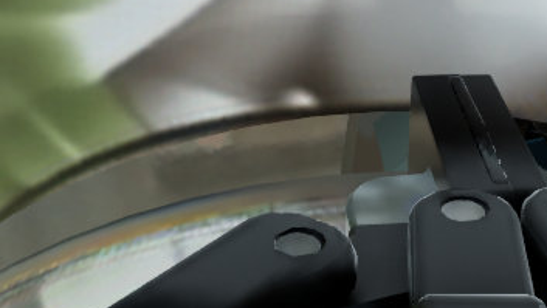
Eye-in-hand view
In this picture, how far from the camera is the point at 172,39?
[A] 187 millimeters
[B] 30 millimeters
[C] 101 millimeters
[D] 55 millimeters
[A] 187 millimeters
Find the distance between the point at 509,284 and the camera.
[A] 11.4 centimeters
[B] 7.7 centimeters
[A] 11.4 centimeters
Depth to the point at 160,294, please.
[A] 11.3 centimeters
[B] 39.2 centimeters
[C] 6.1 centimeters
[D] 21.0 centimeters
[A] 11.3 centimeters
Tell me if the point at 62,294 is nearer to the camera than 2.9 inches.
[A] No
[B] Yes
[A] No
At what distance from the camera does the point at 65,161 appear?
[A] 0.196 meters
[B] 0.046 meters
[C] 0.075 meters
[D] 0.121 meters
[A] 0.196 meters
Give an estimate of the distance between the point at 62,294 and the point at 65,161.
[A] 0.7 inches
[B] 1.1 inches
[B] 1.1 inches
